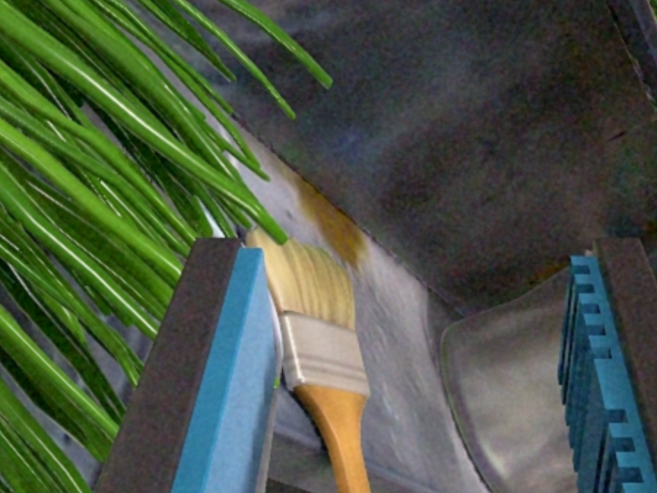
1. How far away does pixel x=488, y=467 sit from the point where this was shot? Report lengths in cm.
52.4cm.
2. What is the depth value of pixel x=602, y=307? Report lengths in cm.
11.0cm.
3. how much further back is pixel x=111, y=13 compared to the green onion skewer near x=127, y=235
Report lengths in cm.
6.8cm.
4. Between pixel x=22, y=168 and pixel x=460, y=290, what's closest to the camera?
Pixel x=22, y=168.
